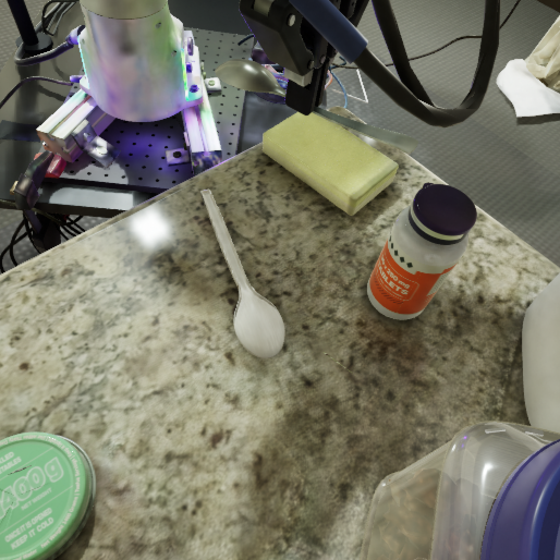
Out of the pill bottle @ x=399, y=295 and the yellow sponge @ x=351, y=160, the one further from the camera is the yellow sponge.
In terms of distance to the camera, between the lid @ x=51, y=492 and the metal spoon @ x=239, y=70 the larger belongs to the metal spoon.
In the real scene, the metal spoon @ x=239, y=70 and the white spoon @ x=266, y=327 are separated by 19 cm, point to point.
